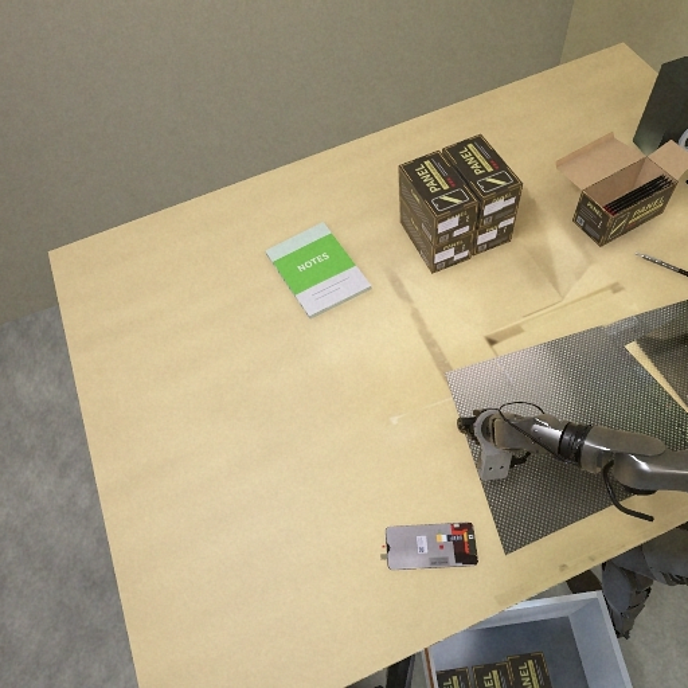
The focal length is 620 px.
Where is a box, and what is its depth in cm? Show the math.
Position in the image: (442, 188)
Edges: (412, 159), (463, 234)
Size in pixels = √((463 − 412)² + (234 − 159)²) = 91 px
True size ≈ 18.8 cm
Depth = focal length × true size ÷ size in pixels = 620 × 18.8 ÷ 91 = 128.1 cm
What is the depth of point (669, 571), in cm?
116.6
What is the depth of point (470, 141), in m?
1.300
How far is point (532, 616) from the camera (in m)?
1.578
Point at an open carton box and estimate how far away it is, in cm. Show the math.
Position in the image: (599, 175)
Edges: (577, 204), (682, 149)
Size in pixels = √((682 − 577)² + (204 − 149)²) = 119 px
True size ≈ 24.3 cm
Depth = focal length × true size ÷ size in pixels = 620 × 24.3 ÷ 119 = 126.6 cm
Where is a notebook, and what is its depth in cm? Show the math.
Position in the image: (317, 249)
Edges: (289, 288), (345, 251)
Size in pixels = √((345 − 289)² + (288 − 251)²) = 67 px
True size ≈ 15.1 cm
Depth = focal length × true size ÷ size in pixels = 620 × 15.1 ÷ 67 = 139.7 cm
